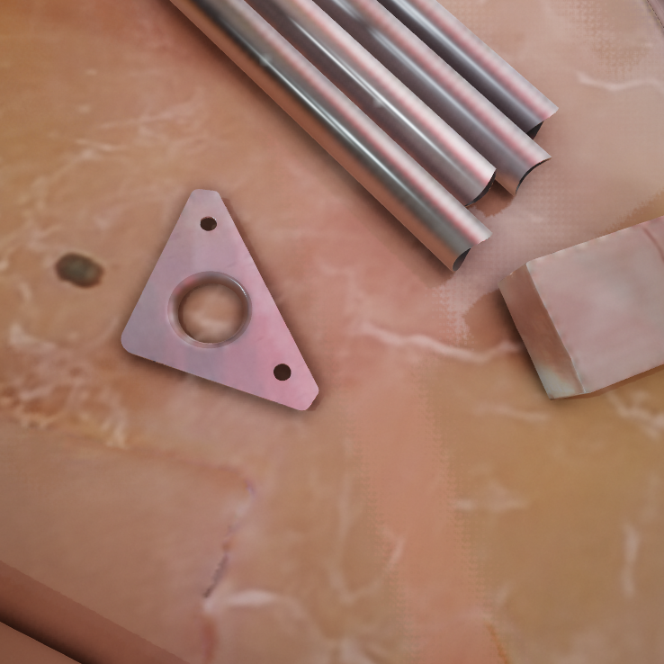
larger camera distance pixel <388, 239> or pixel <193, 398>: Pixel <388, 239>.
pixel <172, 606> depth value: 8.7 inches.
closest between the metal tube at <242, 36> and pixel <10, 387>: Pixel <10, 387>.
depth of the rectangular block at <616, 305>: 10.6 inches.
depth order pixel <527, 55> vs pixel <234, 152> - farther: Pixel <527, 55>.
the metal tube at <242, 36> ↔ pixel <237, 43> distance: 0.2 inches.
